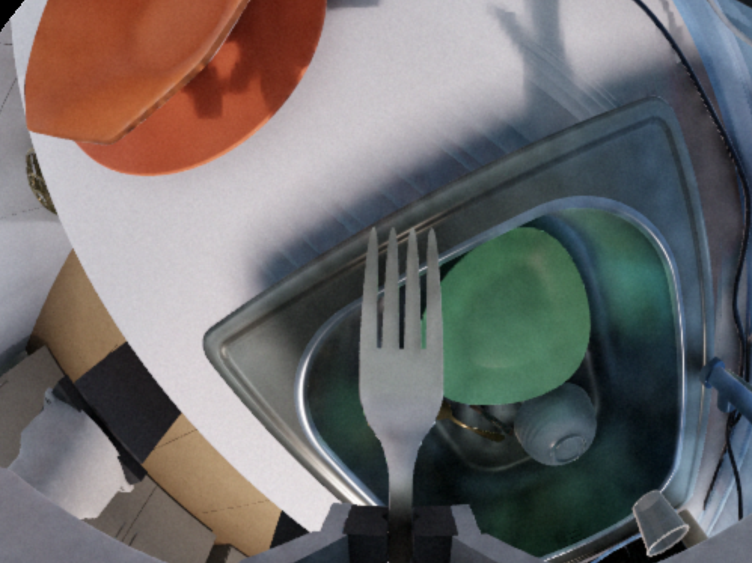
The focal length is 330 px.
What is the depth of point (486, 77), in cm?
16.3
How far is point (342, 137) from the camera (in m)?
0.181
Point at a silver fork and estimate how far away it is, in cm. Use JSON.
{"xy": [409, 411], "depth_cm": 8.6}
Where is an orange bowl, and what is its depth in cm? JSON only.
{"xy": [178, 24], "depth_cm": 12.5}
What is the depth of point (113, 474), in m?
0.290
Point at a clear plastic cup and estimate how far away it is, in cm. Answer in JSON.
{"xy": [656, 524], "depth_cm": 26.6}
